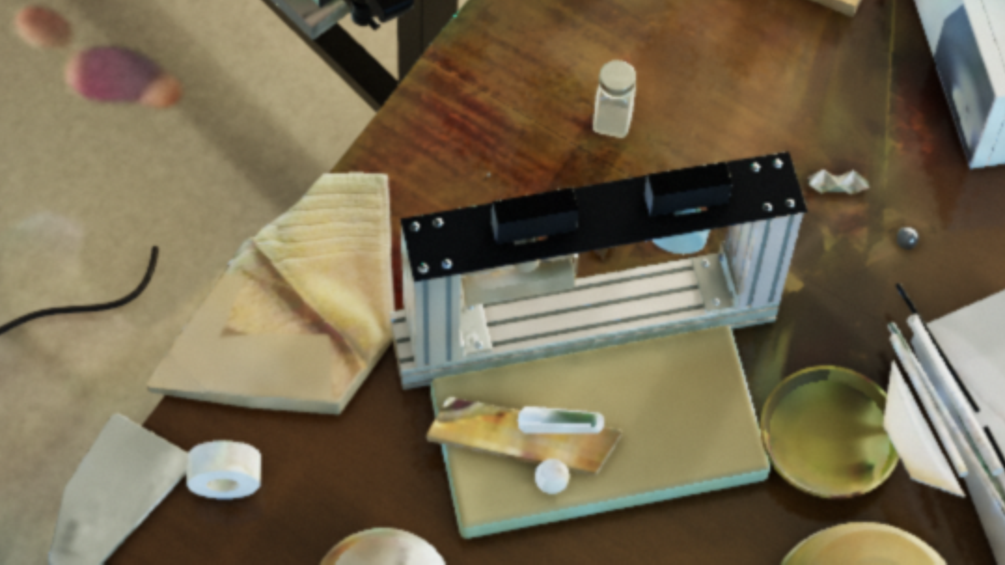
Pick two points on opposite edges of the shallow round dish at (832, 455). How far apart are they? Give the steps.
Real size: about 15.5 cm
Opposite edges: (814, 367), (839, 497)
Size in pixels = sqrt((839 - 814)^2 + (497 - 367)^2) = 132 px
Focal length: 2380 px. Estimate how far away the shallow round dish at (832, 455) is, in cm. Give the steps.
Depth = focal length * real size / size in pixels = 2380 * 15.5 / 132 = 279.5 cm
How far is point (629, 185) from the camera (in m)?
2.58
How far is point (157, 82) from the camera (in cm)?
382.0
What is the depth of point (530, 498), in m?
2.64
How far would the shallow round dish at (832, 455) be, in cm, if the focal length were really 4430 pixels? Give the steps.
Depth = focal length * real size / size in pixels = 4430 * 15.5 / 132 = 520.2 cm
